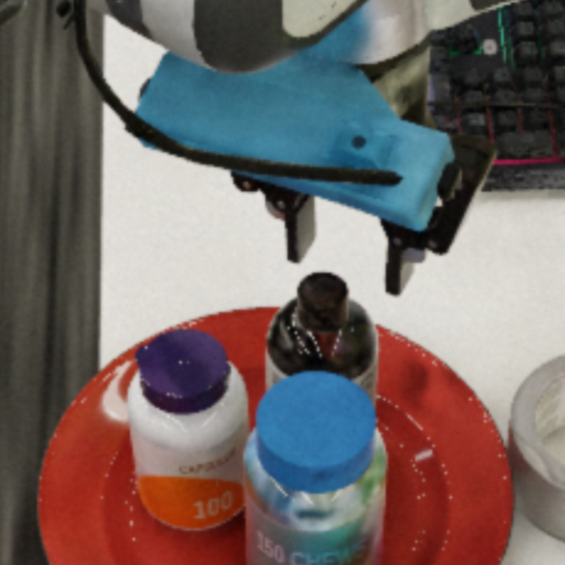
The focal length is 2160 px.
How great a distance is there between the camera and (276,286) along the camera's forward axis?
1.296 metres

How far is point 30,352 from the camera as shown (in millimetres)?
2214

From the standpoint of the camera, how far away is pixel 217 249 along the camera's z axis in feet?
4.318

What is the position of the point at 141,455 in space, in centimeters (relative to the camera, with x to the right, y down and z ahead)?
(-7.5, 9.2, 113.9)

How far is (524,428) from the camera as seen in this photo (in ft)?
3.810

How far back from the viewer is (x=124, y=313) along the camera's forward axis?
128.3 cm

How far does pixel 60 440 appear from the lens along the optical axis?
1192 mm

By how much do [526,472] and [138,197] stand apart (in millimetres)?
331

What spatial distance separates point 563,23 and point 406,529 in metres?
0.393

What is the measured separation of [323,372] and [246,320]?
0.595ft

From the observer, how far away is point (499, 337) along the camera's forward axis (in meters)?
1.267

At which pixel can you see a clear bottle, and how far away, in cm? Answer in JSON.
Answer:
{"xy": [318, 561], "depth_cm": 108.7}

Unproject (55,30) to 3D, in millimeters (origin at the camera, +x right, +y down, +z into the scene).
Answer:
(-265, -293, 2536)

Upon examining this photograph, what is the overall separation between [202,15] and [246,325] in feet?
1.530

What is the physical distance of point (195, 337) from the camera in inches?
44.16

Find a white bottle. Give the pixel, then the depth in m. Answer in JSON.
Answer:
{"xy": [195, 490], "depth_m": 1.142}
